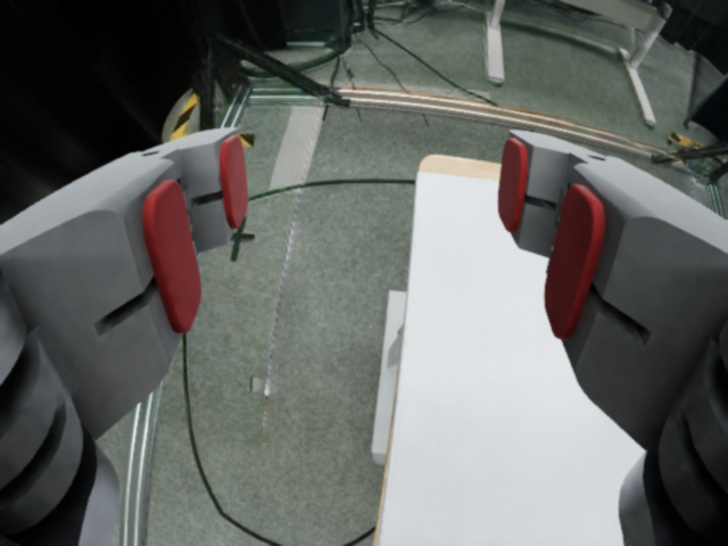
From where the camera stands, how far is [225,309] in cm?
100.0

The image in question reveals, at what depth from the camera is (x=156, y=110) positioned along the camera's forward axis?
114.4 cm

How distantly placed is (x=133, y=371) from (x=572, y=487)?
1.293 ft

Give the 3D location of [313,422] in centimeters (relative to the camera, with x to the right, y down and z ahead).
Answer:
(-13.2, 38.9, 91.1)

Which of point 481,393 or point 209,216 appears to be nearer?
point 209,216

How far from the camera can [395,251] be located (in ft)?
3.434

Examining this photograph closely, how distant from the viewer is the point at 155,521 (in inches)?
31.85

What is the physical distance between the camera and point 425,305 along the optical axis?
0.347 m

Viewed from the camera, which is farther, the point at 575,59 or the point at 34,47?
the point at 575,59

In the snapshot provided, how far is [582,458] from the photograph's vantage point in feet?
0.977

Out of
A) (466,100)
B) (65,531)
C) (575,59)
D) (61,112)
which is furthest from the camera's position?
(575,59)

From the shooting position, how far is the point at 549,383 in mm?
322

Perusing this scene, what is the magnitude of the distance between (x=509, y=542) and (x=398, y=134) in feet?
3.750

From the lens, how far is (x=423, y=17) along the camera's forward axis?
1374 mm

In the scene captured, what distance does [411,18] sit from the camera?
1370mm

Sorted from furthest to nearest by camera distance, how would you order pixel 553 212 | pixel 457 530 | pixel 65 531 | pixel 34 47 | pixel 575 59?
pixel 575 59 → pixel 34 47 → pixel 457 530 → pixel 553 212 → pixel 65 531

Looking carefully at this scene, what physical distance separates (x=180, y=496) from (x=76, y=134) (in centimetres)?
108.7

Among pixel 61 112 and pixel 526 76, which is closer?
pixel 61 112

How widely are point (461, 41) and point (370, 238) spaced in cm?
99.4

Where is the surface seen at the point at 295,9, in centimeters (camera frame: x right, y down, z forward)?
(-25.1, -96.0, 111.0)

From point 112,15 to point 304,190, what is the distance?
2.814 feet

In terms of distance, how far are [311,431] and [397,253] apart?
54.2 centimetres

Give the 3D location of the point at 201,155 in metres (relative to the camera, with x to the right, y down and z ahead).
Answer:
(-0.049, -0.035, 0.101)
